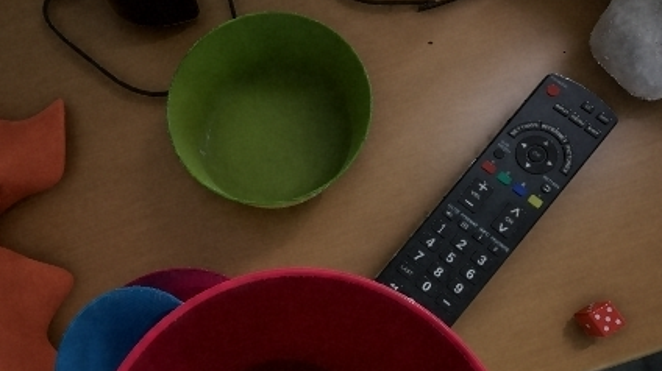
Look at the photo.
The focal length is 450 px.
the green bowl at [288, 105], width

Approx. 0.120 m.

